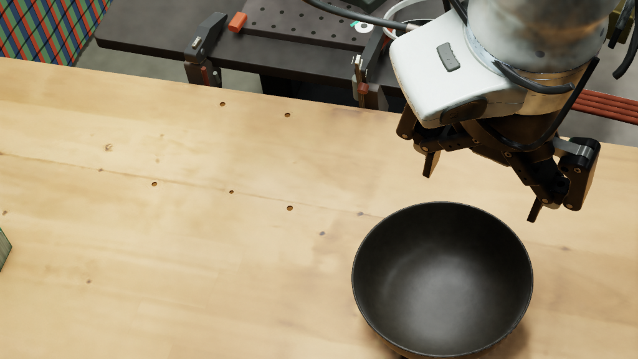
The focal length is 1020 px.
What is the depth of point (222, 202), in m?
1.114
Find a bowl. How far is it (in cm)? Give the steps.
Pixel: (418, 267)
Endpoints: (351, 280), (533, 280)
Span in the image = 533 − 351 = 182 px
Real span ≈ 17.1 cm
Distance = focal length × real span ÷ span in the image = 1020 × 17.1 ÷ 182 = 95.8 cm
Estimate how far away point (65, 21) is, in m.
2.227
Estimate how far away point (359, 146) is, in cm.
114.2
